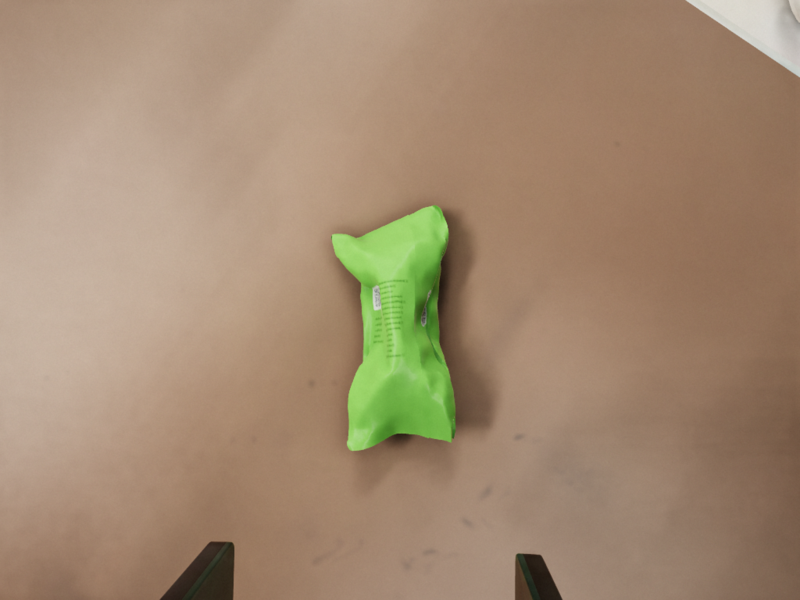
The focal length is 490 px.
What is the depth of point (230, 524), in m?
0.284
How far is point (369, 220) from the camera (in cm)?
28.6
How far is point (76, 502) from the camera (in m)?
0.285
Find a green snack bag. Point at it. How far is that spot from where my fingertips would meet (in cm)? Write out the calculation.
Where the fingertips would meet: pixel (376, 571), depth ≈ 14.7 cm
Green snack bag: pixel (407, 298), depth ≈ 24.8 cm
Ahead = object depth − fingertip depth = 24.8 − 14.7 = 10.1 cm
Right of the fingertips ≈ 1.1 cm
Down from the fingertips ≈ -8.2 cm
Total distance = √(ahead² + right² + down²) = √(10.1² + 1.1² + (-8.2)²) = 13.1 cm
